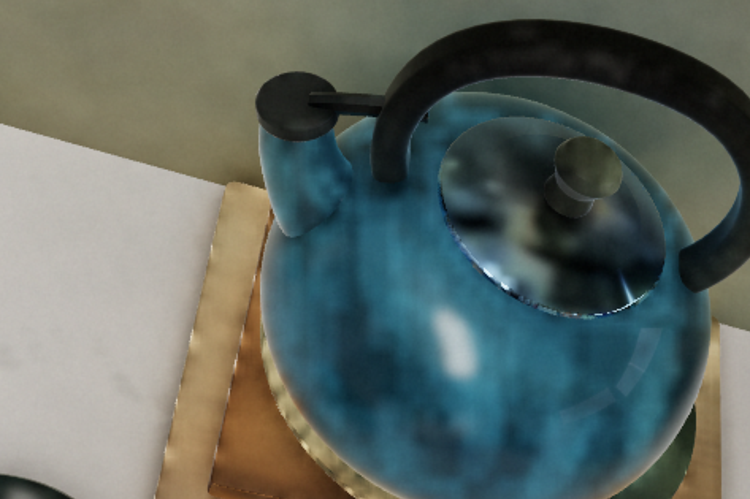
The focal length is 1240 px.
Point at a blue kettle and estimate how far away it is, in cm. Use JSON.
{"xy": [517, 265], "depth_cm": 47.6}
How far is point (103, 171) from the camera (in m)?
0.649
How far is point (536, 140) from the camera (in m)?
0.509
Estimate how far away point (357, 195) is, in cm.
49.6
